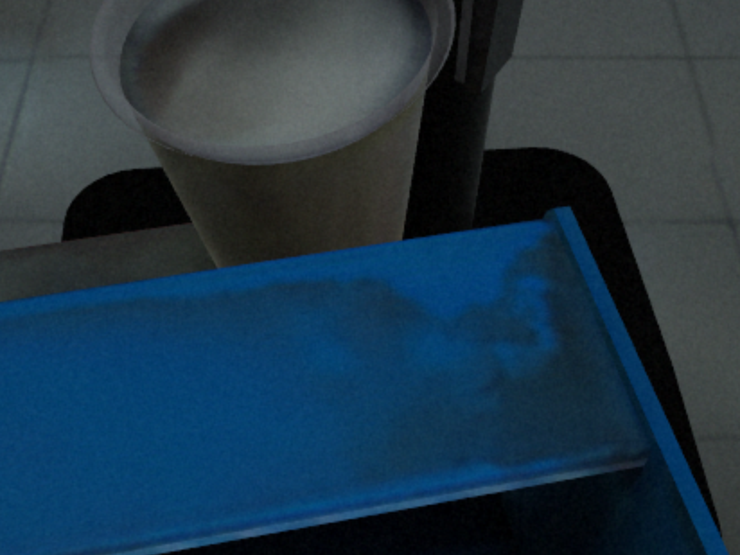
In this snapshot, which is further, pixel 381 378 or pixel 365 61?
pixel 365 61

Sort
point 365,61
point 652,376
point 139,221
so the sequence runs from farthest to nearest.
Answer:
point 139,221 > point 652,376 > point 365,61

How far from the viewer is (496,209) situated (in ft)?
3.624

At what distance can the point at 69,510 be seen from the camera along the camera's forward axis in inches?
5.18

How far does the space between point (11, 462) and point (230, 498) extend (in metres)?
0.029

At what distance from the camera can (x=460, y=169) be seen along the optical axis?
677 millimetres

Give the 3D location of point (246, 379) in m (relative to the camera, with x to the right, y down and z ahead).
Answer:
(-0.017, 0.014, 0.144)

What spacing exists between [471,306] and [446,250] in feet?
0.035

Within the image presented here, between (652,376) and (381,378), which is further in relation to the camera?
(652,376)

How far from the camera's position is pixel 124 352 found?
0.481ft

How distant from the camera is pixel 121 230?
3.521 feet

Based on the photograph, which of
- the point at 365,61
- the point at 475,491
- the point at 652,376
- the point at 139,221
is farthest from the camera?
the point at 139,221

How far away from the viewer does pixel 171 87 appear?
0.261 metres

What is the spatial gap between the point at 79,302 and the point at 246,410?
3.1 cm

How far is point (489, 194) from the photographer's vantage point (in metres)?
1.117

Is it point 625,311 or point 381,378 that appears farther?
point 625,311

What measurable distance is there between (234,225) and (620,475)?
0.145m

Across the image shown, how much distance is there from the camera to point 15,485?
0.134 meters

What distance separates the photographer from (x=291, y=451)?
138 millimetres

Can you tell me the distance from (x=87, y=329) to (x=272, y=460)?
1.34 inches

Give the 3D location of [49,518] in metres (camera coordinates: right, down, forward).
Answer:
(-0.040, 0.030, 0.131)

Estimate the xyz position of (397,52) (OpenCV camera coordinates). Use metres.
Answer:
(0.007, -0.055, 0.263)
